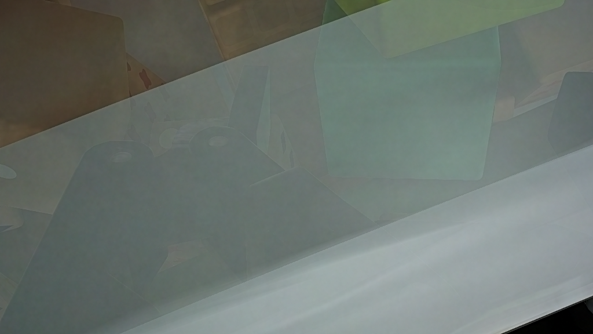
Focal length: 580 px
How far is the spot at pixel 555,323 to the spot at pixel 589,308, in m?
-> 0.005 metres.
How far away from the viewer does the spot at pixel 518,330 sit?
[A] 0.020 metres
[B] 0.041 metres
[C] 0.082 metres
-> C
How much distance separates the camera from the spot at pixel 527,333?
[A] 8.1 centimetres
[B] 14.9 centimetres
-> A
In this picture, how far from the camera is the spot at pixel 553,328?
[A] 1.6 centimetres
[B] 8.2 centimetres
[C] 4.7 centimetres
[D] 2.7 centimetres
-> B
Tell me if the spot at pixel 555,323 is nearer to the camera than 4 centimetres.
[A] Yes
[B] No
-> B
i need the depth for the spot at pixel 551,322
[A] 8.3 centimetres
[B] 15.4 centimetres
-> A
